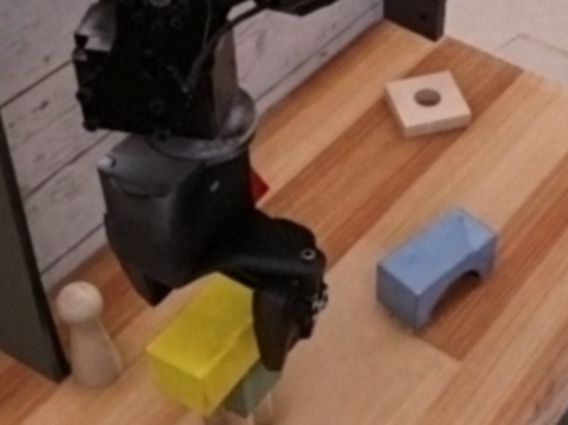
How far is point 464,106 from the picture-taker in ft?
2.155

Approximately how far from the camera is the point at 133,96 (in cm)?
35.0

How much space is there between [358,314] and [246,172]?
0.615ft

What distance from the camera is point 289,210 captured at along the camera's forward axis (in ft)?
2.021

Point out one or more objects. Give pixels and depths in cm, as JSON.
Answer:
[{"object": "natural wood block", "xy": [424, 88], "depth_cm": 67.0}, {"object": "arch block", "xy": [429, 266], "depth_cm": 54.1}, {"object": "bare wooden pawn", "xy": [99, 362], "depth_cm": 52.9}]

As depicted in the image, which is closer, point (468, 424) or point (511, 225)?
point (468, 424)

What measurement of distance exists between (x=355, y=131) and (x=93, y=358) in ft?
0.724

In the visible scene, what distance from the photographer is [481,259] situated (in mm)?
557

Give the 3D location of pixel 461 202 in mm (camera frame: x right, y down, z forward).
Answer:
(101, -6, 615)

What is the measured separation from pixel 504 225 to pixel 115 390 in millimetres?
226

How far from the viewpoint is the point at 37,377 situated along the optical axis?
1.791 ft

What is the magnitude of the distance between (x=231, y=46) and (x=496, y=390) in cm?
24.4

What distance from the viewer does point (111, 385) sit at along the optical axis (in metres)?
0.540

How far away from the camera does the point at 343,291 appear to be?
1.881ft

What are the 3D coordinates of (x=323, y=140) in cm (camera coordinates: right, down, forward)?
(2.4, -4.3, 65.5)

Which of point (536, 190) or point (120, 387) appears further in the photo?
point (536, 190)

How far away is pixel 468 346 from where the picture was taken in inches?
21.42

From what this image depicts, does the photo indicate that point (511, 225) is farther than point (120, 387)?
Yes
